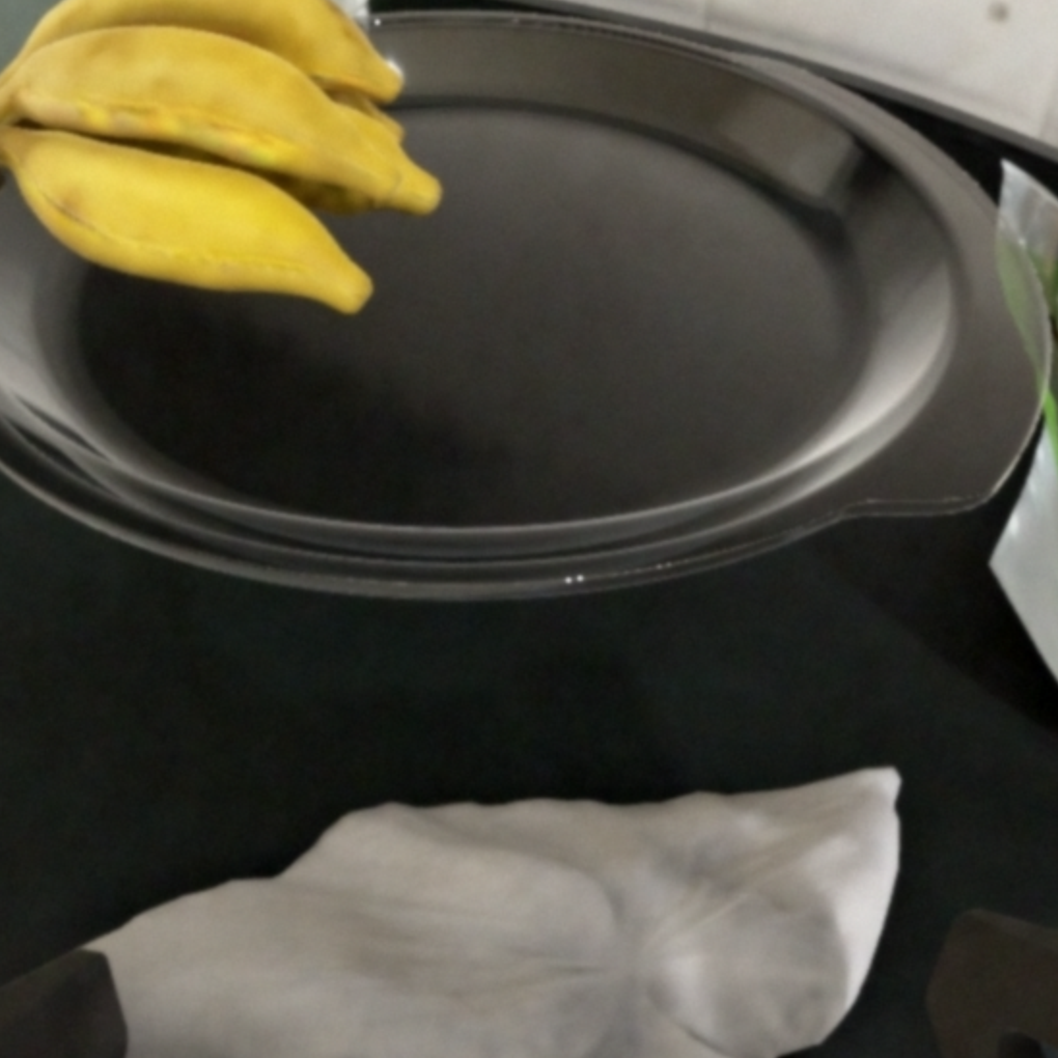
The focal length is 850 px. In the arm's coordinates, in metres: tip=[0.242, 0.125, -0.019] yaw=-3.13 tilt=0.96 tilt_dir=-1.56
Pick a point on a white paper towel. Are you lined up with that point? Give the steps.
White paper towel: at (585, 1028)
Where the gripper would land if it went straight down: (541, 1026)
Offset right in the picture: about 0.005 m
Offset up in the picture: about 0.000 m
Picture right, in the arm's axes = (cos(yaw), sin(yaw)) = (cos(-3.13), sin(-3.13)) = (-1.000, -0.012)
Picture up, in the arm's axes = (-sin(yaw), cos(yaw)) = (0.012, -1.000)
Move = offset right * picture right + offset up * picture up = 0.005 * (-1.000, -0.012) + 0.000 * (0.012, -1.000) = (-0.005, 0.000) m
New position = tip + move = (0.242, 0.125) + (-0.005, 0.000) = (0.237, 0.125) m
Length of the move = sqrt((-0.005)^2 + 0.000^2) = 0.005 m
Lined up (within 0.02 m)? 0.005 < 0.02, so yes
